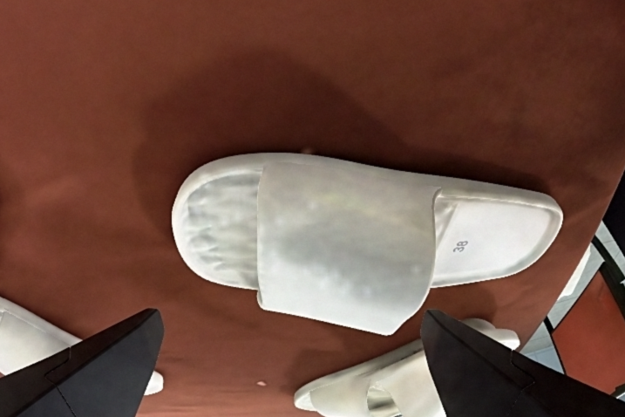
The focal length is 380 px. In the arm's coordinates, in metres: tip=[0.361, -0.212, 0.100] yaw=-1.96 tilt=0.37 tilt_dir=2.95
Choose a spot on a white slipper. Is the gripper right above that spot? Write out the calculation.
White slipper: at (337, 238)
Spot straight below the gripper: (284, 218)
Error right in the image ≈ 0.020 m
Error up in the image ≈ -0.004 m
Image right, in the arm's axes = (cos(yaw), sin(yaw)) = (cos(-1.96), sin(-1.96)) = (-0.379, -0.925)
Image up, in the arm's axes = (-sin(yaw), cos(yaw)) = (0.925, -0.379)
Move = error right × image right + error up × image up = 0.020 × (-0.379, -0.925) + (-0.004) × (0.925, -0.379) = (-0.011, -0.017) m
Target = tip + move = (0.361, -0.212) + (-0.011, -0.017) = (0.350, -0.229) m
Length of the move = √((-0.011)² + (-0.017)²) = 0.02025 m
Lined up (within 0.02 m)? 0.02025 ≥ 0.02, so no
